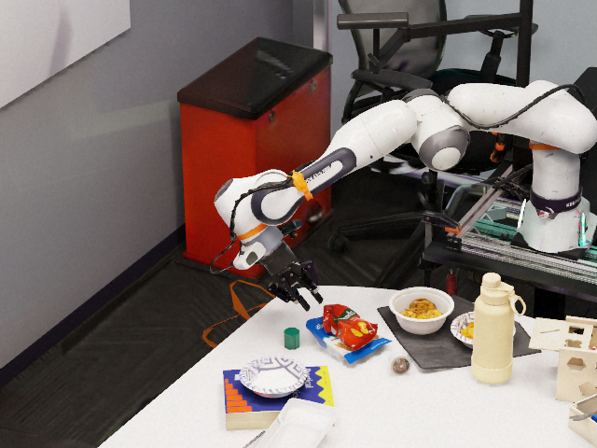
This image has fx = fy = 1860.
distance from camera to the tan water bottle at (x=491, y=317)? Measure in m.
approx. 4.16 m
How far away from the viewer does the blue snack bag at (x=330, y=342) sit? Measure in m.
approx. 4.36 m
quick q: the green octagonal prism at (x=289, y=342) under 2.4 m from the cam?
nope
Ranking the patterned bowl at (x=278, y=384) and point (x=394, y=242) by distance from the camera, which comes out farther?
point (x=394, y=242)
